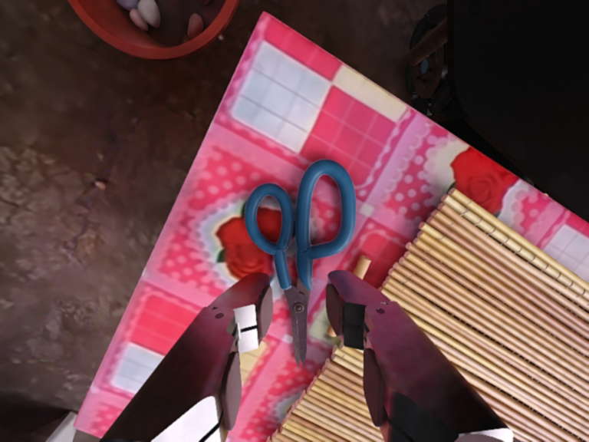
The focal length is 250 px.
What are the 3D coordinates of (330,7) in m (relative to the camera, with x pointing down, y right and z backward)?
(-0.379, 0.063, -0.440)

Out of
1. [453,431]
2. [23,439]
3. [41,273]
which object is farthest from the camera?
[23,439]

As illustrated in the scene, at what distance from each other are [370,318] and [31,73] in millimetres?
707

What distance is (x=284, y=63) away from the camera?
188mm

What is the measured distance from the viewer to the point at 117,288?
0.569 m

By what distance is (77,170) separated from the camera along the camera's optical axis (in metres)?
0.506

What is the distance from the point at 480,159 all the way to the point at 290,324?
22.2 centimetres

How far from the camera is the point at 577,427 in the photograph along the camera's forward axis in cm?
25.7

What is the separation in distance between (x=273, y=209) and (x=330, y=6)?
44.1 centimetres

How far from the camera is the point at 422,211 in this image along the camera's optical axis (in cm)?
21.6

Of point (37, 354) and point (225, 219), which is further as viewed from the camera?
point (37, 354)

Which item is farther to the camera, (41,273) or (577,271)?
(41,273)

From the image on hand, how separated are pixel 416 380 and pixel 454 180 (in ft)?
0.563

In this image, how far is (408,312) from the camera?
0.740ft

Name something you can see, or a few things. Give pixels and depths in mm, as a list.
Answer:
- pebble (194, 30): 425 mm
- blue handled scissors (344, 181): 196 mm

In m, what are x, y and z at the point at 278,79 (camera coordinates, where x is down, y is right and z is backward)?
(-0.109, -0.013, -0.190)

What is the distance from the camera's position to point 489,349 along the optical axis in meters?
0.234

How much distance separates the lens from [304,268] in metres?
0.215
